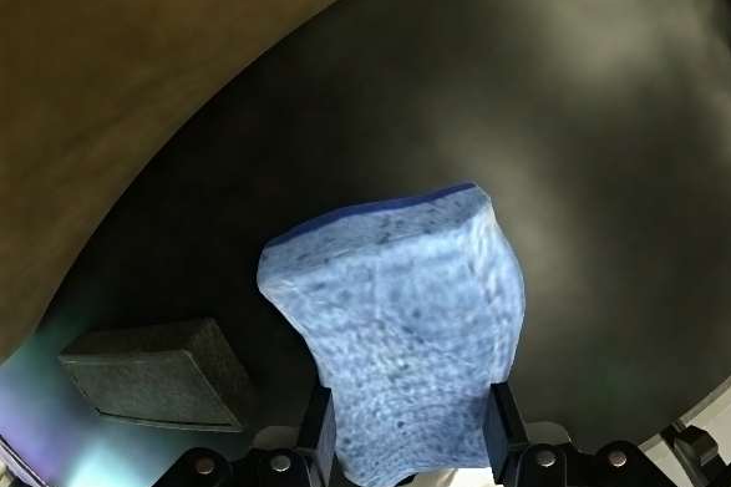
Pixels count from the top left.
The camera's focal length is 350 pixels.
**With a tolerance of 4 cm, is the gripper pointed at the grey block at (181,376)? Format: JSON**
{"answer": false}

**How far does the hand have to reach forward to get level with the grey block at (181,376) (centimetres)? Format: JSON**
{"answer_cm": 0.7}

